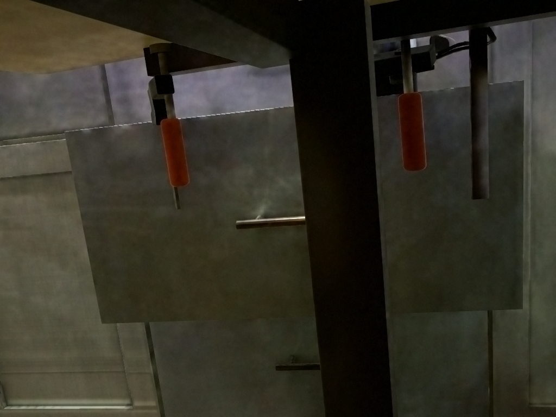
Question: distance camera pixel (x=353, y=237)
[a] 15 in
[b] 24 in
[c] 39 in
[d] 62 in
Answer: [a]

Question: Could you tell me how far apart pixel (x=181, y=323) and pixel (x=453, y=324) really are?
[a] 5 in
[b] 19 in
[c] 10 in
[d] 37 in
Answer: [b]

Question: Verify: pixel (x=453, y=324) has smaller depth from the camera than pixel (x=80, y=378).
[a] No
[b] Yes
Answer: [b]

